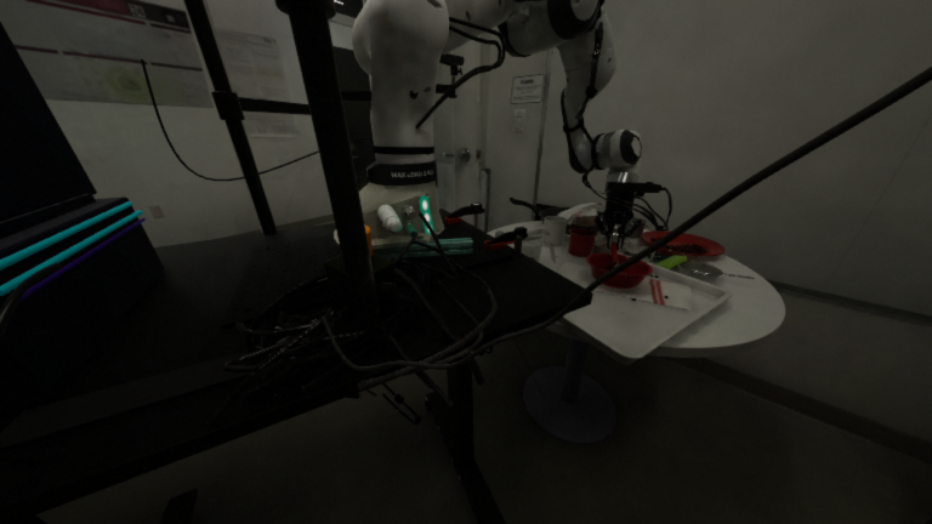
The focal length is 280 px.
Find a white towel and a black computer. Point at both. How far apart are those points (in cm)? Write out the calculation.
White towel: at (672, 291), depth ≈ 75.4 cm
Black computer: at (50, 323), depth ≈ 28.4 cm
Gap in the image plane ≈ 97.6 cm
Depth gap = 75.4 - 28.4 = 47.0 cm
Straight-line distance = √(gap in the image plane² + depth gap²) = √(97.6² + 47.0²) = 108.3 cm
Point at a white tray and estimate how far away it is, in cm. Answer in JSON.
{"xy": [625, 340], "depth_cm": 58.6}
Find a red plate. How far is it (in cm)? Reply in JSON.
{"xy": [710, 246], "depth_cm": 103.0}
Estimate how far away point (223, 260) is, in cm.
56.3
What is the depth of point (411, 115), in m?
0.466
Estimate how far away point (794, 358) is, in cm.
118.6
